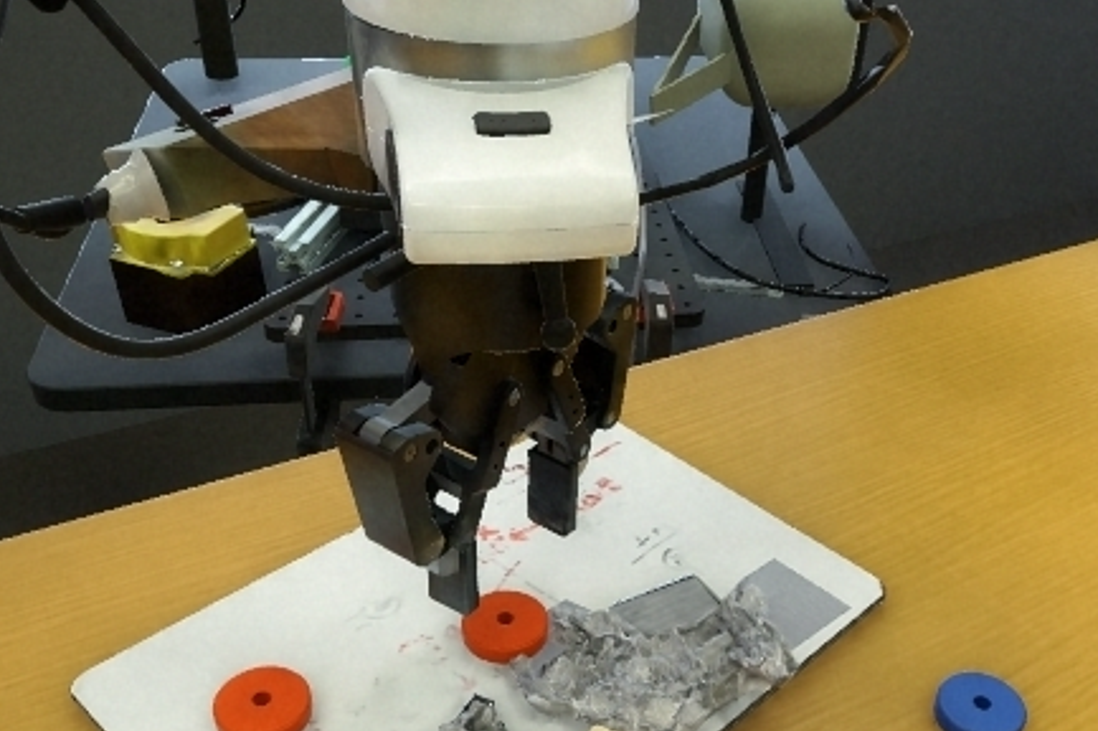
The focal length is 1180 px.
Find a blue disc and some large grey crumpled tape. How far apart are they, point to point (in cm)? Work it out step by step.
Blue disc: at (995, 724), depth: about 48.8 cm
Large grey crumpled tape: at (609, 684), depth: about 48.4 cm
Difference across the image: about 16.0 cm
Depth difference = 48.8 - 48.4 = 0.4 cm
Distance = sqrt(difference across the image^2 + depth difference^2) = sqrt(16.0^2 + 0.4^2) = 16.0 cm
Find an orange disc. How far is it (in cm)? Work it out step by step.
Location: (503, 633)
Edges: (461, 626), (547, 626)
Apparent size = 547 - 461 = 86 px
Actual size: about 3.6 cm
Distance from the camera = focal length * actual size / apparent size = 1180 * 3.6 / 86 = 49.4 cm
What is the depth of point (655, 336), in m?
0.765
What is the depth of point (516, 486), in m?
0.597
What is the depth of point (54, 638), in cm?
50.9
